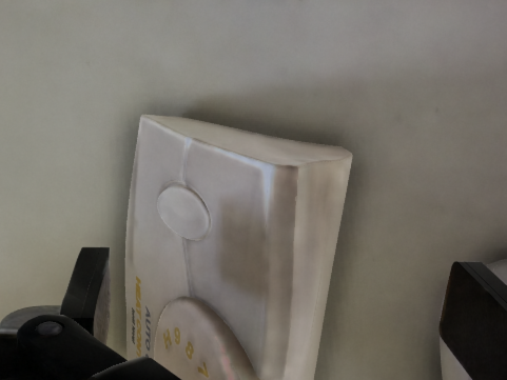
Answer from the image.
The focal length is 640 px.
Tell me which way, left or right, the TCP should go for the point at (326, 146).

right

After a 5 in push forward along its pointing axis, is the end effector still shy of the point at (326, 146)?

no

what correction lines the end effector up with the point at (343, 198)? horizontal and vertical
Report lengths in inches. Round it.

right 1 in / up 0 in

Using the camera on the wrist, should the hand be nudged up or down to point right at the point at (326, 146)?

up

0.8 in forward along the gripper axis — would that still leave it short of the point at (343, 198)?

yes

